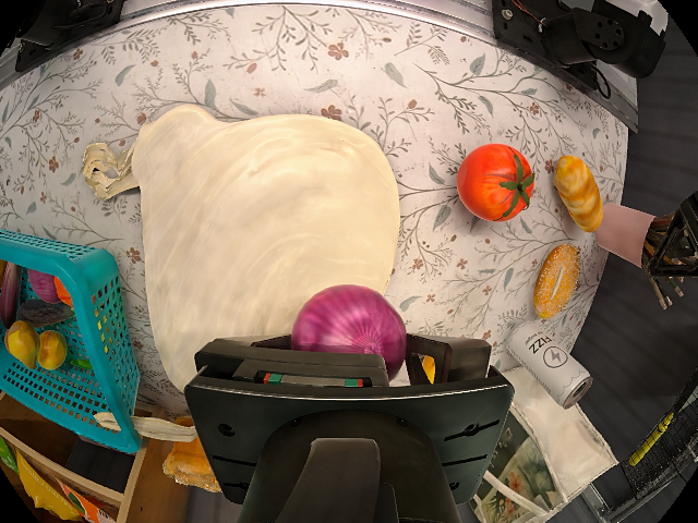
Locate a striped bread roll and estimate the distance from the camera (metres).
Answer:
(581,178), 0.239 metres

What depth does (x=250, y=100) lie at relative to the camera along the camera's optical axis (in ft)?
0.688

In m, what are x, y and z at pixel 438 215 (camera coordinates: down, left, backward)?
(-0.049, -0.095, -0.280)

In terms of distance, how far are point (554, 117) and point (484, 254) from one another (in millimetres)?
211

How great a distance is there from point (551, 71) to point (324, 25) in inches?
11.43

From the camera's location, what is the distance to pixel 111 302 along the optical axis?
8.45 inches

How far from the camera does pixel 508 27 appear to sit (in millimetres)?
196

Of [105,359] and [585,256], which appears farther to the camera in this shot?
[585,256]

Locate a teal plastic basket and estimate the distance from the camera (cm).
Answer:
[100,269], 19.4 cm

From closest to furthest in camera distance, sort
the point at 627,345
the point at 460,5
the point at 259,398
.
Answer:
the point at 259,398 < the point at 460,5 < the point at 627,345

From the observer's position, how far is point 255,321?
0.251 m

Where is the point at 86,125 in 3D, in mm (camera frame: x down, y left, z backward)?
(-143, 277, -175)

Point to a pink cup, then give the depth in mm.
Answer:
[624,224], 270 mm

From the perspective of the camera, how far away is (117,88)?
0.171 metres

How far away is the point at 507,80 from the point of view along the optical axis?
0.233 meters

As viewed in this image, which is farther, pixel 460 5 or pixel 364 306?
pixel 460 5

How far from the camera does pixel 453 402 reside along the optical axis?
6.7cm

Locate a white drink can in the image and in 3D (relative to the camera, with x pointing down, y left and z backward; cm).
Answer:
(560, 387), at (15.5, -25.9, -24.9)

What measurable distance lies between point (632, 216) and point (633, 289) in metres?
0.191

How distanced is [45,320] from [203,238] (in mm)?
288

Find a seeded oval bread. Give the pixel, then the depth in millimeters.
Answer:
[555,288], 305 millimeters

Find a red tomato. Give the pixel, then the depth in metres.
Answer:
[506,173], 0.200 metres

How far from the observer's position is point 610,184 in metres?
0.309
